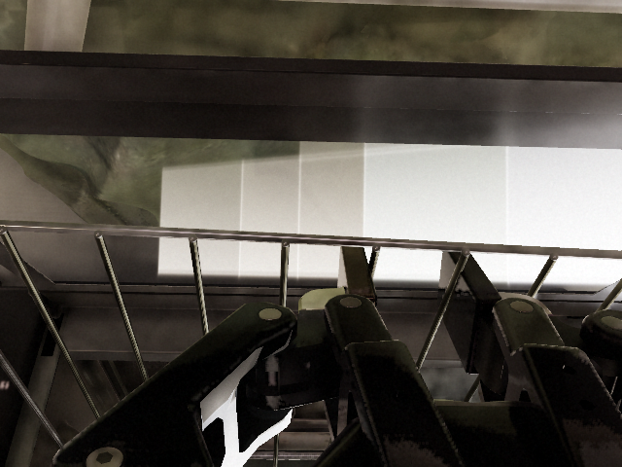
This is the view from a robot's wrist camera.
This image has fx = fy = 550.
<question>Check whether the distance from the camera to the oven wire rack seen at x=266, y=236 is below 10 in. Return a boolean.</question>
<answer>true</answer>
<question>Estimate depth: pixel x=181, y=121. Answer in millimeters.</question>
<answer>124</answer>
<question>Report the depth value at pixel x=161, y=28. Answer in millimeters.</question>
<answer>149</answer>
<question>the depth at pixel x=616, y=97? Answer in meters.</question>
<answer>0.114</answer>
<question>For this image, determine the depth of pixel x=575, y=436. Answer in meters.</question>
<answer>0.080</answer>
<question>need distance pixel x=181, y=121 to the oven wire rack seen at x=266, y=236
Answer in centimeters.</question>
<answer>3.6</answer>
